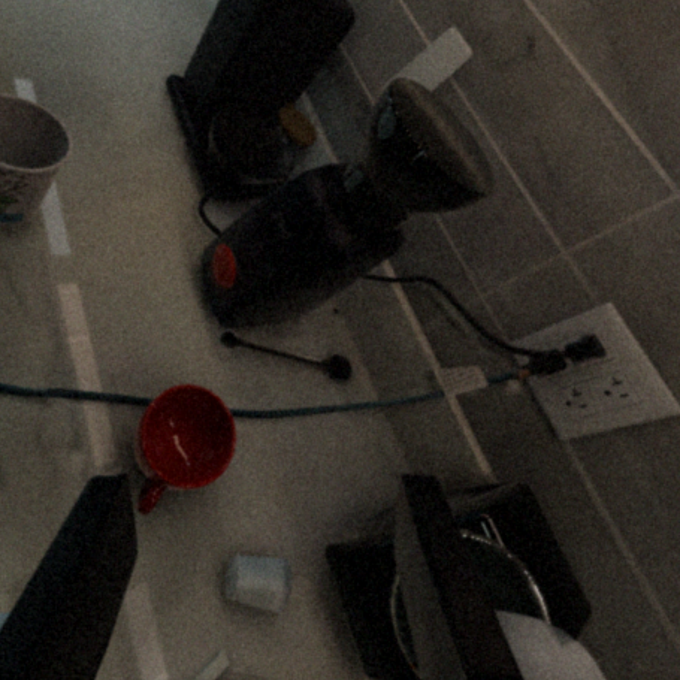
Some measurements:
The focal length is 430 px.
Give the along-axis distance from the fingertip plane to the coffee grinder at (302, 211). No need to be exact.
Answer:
Approximately 40 cm.
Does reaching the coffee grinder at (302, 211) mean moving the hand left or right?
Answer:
My answer: right.
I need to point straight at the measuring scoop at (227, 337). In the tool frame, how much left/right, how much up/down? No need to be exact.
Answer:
In the tool frame, pointing the fingers straight at the measuring scoop at (227, 337) calls for a shift of 6 cm to the left and 14 cm down.
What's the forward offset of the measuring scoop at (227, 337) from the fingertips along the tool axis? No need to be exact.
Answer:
41 cm in the pointing direction.
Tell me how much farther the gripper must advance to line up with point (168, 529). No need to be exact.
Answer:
About 25 cm.
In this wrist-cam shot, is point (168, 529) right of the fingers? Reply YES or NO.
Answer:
NO
